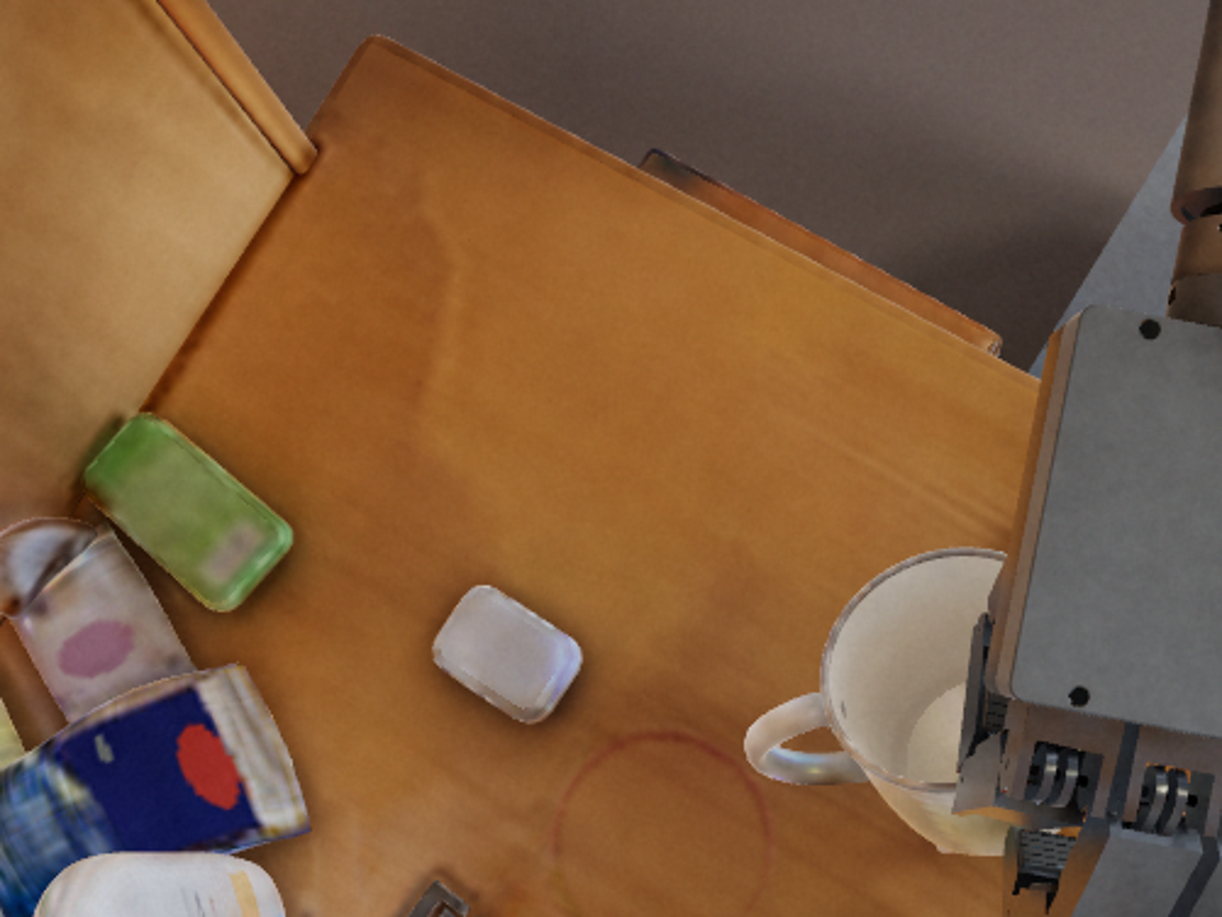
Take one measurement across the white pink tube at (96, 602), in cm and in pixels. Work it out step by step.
Real size: about 5.6 cm
Opposite edges: (26, 649), (141, 573)
Apparent size = sqrt((141 - 26)^2 + (649 - 573)^2) = 138 px
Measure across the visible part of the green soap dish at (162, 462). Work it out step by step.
Real size: about 4.8 cm
Opposite edges: (148, 553), (223, 468)
Apparent size = sqrt((223 - 148)^2 + (553 - 468)^2) = 113 px
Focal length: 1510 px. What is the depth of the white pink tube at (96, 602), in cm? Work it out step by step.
Depth = focal length * real size / apparent size = 1510 * 5.6 / 138 = 61.3 cm
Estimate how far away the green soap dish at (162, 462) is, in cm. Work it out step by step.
Depth = focal length * real size / apparent size = 1510 * 4.8 / 113 = 64.1 cm
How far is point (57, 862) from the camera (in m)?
0.614
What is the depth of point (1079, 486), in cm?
37.9
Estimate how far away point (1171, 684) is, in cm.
38.1
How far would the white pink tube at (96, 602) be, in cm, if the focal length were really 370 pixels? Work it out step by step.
Depth = focal length * real size / apparent size = 370 * 5.6 / 138 = 15.0 cm
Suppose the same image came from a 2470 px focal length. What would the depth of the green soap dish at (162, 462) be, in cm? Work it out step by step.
Depth = focal length * real size / apparent size = 2470 * 4.8 / 113 = 104.9 cm
